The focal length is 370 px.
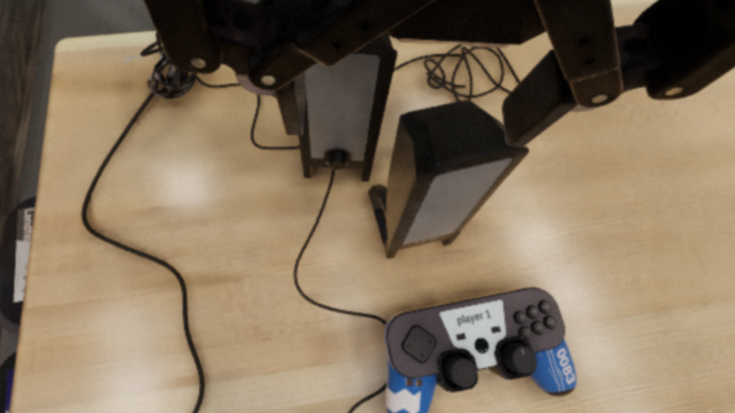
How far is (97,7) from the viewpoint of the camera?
58.99 inches

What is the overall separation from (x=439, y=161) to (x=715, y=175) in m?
0.38

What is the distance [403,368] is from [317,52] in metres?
0.25

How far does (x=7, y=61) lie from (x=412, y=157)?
78.09 inches

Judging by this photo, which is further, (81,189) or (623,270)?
(623,270)

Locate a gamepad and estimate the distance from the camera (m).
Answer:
(510, 326), 0.298 m

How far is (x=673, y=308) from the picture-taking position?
0.36 m

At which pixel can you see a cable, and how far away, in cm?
[431, 76], 38.2 cm

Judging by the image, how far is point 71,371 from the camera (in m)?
0.29

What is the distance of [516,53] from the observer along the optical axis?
16.47 inches

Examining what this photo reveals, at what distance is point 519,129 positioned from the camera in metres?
0.15

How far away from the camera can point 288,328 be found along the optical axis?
0.32 meters

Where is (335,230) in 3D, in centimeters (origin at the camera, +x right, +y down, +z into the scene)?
(-3.1, 2.2, 34.6)

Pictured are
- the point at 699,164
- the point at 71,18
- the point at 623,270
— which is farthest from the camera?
the point at 71,18

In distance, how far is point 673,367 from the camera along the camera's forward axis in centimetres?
34.3

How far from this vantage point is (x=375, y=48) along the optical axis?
0.670ft

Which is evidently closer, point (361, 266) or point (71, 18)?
point (361, 266)

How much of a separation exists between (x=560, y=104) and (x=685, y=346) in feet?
1.14

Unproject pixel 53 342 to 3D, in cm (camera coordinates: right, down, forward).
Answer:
(-26.1, 11.2, 29.8)
